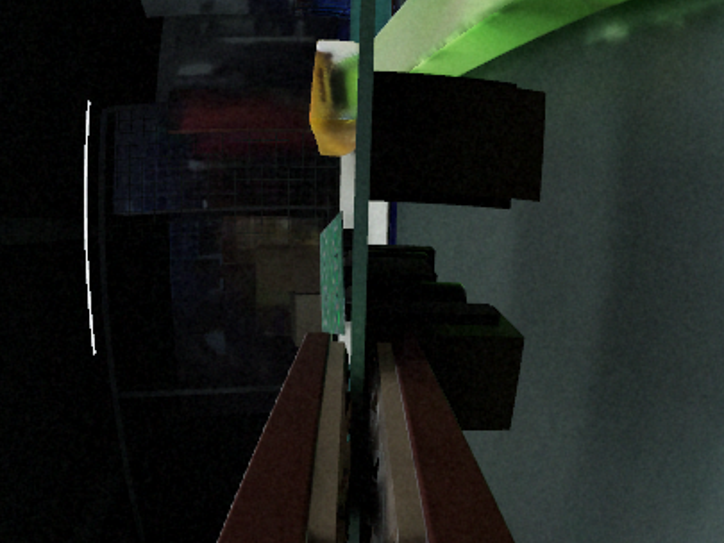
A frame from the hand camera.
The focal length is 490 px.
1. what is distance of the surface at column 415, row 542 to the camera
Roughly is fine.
I'd estimate 1 in.
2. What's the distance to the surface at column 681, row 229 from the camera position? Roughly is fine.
Roughly 6 in from the viewpoint.
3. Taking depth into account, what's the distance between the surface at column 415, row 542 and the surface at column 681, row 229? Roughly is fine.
I'd say 6 in.
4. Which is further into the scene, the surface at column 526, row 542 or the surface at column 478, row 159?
The surface at column 526, row 542 is more distant.
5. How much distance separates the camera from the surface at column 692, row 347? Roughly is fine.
I'd say 5 in.
